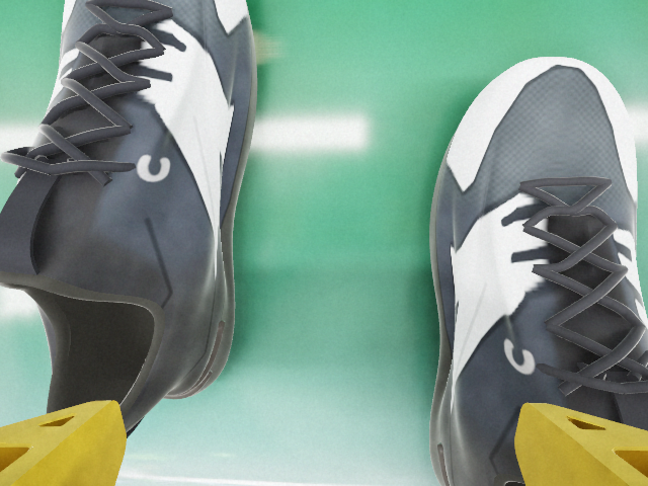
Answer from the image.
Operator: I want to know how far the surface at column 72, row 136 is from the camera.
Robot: 12 centimeters
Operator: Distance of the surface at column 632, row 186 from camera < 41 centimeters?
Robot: Yes
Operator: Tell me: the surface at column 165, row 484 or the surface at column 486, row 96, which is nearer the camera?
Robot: The surface at column 486, row 96
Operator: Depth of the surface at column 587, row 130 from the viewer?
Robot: 16 centimeters
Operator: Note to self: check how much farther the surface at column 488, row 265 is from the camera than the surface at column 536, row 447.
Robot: 7 centimeters
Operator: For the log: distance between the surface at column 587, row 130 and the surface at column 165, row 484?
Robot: 29 centimeters
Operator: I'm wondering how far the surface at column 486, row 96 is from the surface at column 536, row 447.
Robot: 13 centimeters
